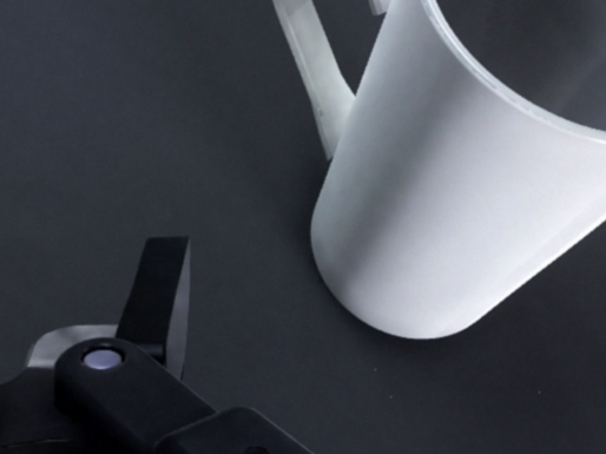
how far away is pixel column 413, row 229 from the white mug at column 452, row 139
Measure in cm.
About 4.0 centimetres.
depth from camera for the white mug at column 452, row 139
Measure in cm.
About 21.3 centimetres.
Length of the straight line joining pixel column 111, row 350 and pixel column 109, row 387 in cm?
About 1.3 centimetres.
Tell me how far into the scene pixel column 109, row 387 sits, measured from the camera. Measure in cm.
About 10.8 centimetres.
Am I right that pixel column 252, row 362 is closer to the camera than pixel column 413, row 229, or not? Write 1 for yes and 0 for no.
0
